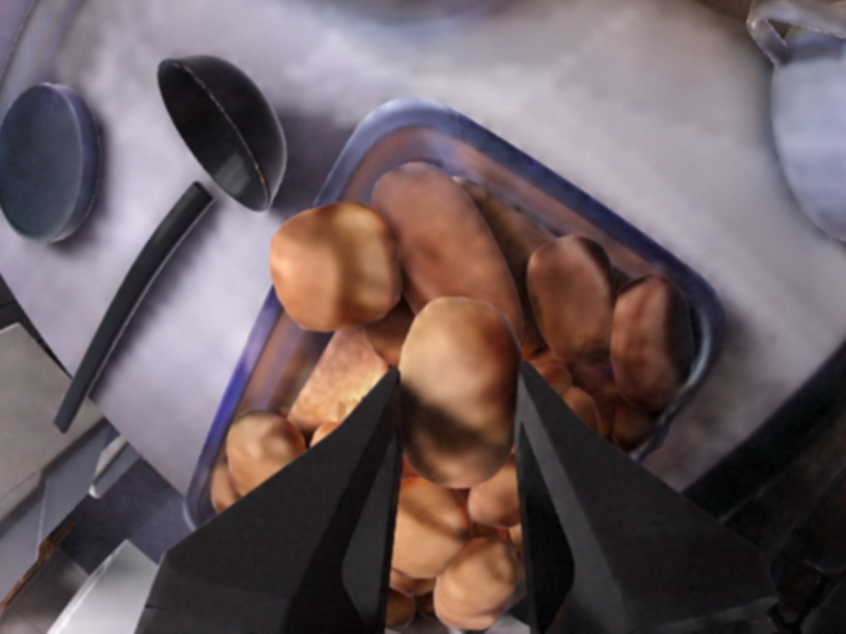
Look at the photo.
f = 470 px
[request] Tell me the horizontal and vertical moves to align the end effector with the round lid near 38,198.
A) right 234 mm, then up 24 mm
B) left 234 mm, then down 24 mm
C) right 234 mm, then down 24 mm
D) left 234 mm, then up 24 mm
[reply] D
[request] What's the straight-line gap from fingertip to the black ladle near 249,170?
A) 312 mm
B) 143 mm
C) 30 mm
D) 65 mm
[reply] B
[request] What's the approach-axis offset to the round lid near 38,198 from the fingertips?
A) 55 mm
B) 93 mm
[reply] B
